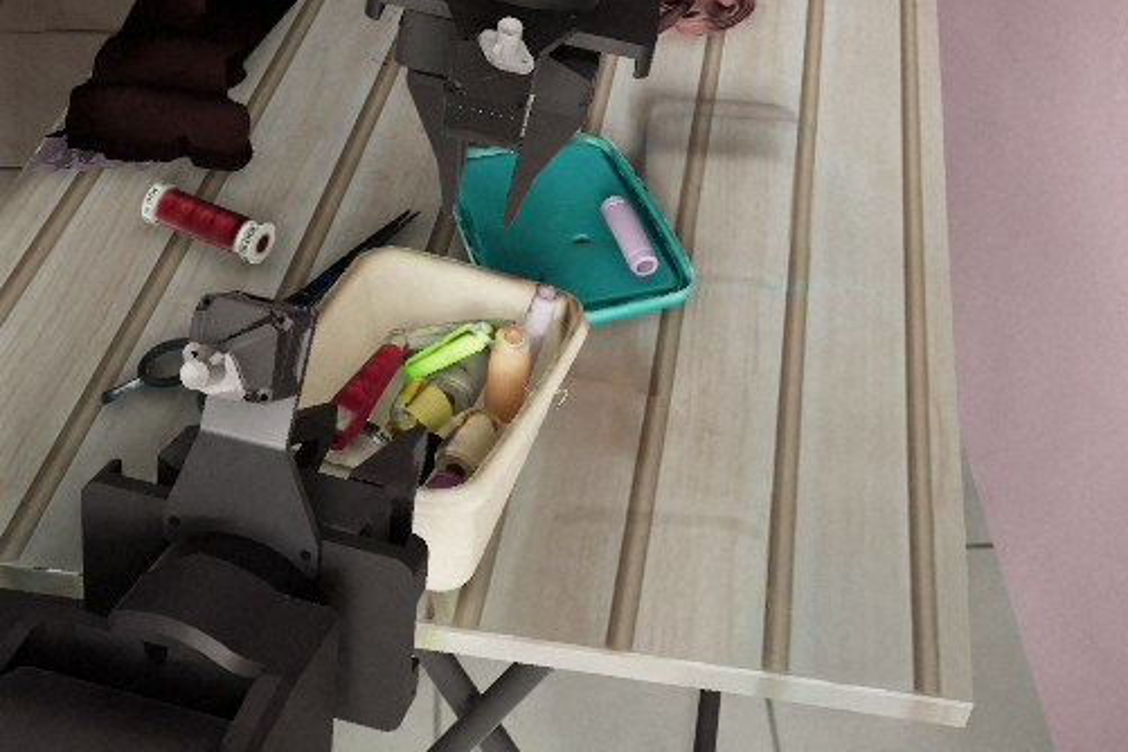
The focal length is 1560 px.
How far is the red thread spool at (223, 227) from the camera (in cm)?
70.0
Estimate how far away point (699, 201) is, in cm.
78.4
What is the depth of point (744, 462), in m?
0.653
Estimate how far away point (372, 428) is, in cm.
61.1
